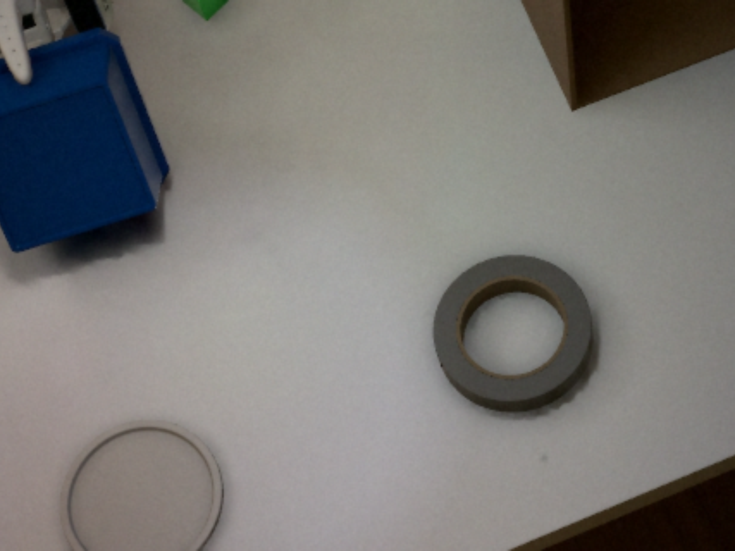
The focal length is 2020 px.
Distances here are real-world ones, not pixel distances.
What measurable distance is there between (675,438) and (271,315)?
0.261 m

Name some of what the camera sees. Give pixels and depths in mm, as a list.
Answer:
- blue box [90, 157]: 1220 mm
- coaster [185, 491]: 1208 mm

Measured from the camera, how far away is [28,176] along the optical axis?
1222 mm

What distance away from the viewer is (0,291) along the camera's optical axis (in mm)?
1288

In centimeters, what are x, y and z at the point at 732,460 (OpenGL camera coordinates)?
(21.3, -10.8, -117.2)

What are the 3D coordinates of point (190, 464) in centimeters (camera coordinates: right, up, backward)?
(-10.7, -11.3, -121.5)

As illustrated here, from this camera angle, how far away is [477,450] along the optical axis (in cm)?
119.2

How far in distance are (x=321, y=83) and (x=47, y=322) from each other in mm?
235

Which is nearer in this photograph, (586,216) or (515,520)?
(515,520)

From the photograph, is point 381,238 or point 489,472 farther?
point 381,238

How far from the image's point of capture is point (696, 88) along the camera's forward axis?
4.165ft

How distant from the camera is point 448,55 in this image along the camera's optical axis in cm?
130.8

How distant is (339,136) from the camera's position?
4.252ft

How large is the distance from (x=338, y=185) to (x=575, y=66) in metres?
0.170

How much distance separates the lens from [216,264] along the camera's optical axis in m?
1.272

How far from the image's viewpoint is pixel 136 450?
48.19 inches

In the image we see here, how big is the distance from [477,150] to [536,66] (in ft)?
0.231
